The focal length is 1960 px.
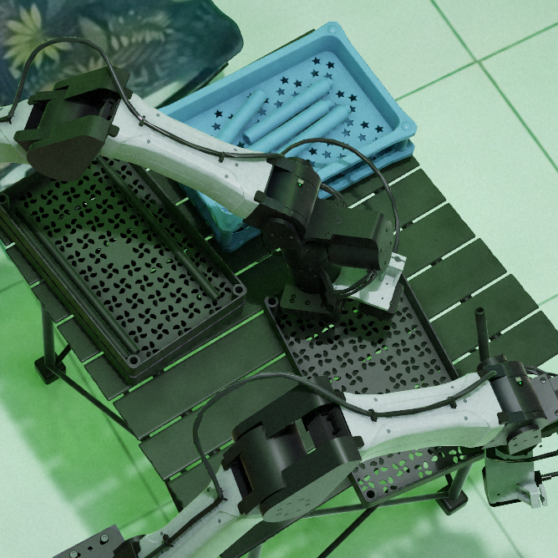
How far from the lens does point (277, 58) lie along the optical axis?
2413 mm

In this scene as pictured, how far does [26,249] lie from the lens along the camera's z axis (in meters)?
2.326

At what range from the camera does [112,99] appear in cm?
208.2

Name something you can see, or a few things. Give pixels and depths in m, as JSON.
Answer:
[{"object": "long black rod", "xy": [481, 337], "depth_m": 2.132}, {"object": "blue cylinder", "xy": [266, 124], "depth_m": 2.383}, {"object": "black tray", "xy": [381, 382], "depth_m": 2.314}]

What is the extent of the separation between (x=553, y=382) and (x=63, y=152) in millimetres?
568

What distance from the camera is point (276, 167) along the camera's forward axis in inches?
83.20

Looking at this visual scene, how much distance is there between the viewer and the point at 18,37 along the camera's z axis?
284.6 centimetres

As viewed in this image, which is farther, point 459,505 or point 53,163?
point 459,505

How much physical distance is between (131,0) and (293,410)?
3.963 ft

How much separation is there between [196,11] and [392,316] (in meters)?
0.823

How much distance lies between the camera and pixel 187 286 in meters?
2.317

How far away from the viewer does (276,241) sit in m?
2.138

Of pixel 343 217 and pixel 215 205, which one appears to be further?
pixel 215 205

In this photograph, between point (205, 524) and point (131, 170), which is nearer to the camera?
point (205, 524)

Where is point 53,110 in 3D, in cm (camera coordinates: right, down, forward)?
(-24.4, -18.1, 210.9)

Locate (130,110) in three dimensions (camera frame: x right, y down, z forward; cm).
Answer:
(-15.6, -17.7, 206.0)

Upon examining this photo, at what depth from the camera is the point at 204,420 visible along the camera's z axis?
228.1 cm

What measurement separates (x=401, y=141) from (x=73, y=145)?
19.84 inches
